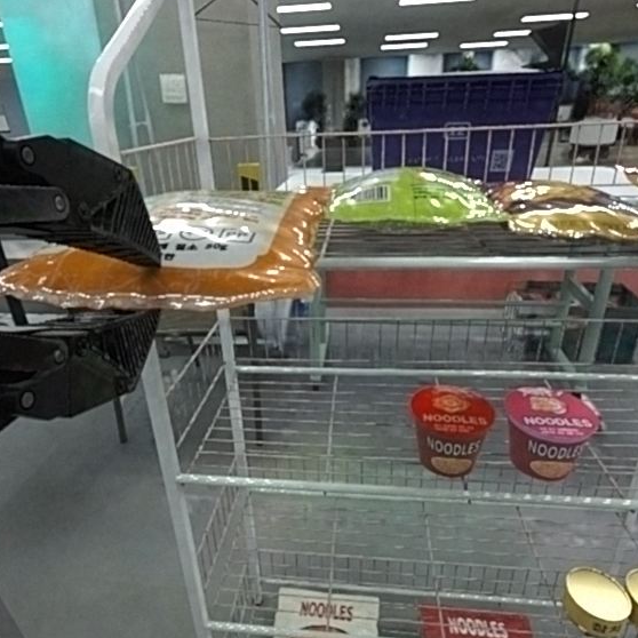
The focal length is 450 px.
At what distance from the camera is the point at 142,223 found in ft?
0.542

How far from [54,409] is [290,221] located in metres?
0.166

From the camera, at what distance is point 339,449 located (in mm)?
1438

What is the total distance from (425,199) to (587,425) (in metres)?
0.301

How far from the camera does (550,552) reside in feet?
3.617

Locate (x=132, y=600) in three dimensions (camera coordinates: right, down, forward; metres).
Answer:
(-0.418, 0.627, 1.000)

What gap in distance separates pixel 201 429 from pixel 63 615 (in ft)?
2.126

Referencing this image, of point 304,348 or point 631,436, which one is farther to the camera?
point 304,348

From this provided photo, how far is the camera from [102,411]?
164.8 centimetres

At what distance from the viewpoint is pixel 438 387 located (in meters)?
0.564

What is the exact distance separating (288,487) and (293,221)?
1.165 ft

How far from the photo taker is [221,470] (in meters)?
1.363

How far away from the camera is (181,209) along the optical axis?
235 millimetres

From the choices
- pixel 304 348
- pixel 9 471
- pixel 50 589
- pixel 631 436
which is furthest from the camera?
pixel 304 348

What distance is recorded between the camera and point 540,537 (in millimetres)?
1140

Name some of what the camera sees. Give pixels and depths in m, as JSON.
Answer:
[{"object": "green snack bag", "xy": [446, 192], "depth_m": 0.415}, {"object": "gold tin", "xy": [588, 611], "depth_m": 0.615}, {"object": "white wire rack", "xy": [159, 414], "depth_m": 0.483}, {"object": "dark brown snack bag", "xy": [584, 224], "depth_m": 0.382}, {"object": "red container", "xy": [553, 444], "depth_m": 0.486}]

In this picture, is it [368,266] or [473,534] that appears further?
[473,534]

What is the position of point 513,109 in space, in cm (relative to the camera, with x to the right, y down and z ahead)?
(56.1, -60.7, 130.6)
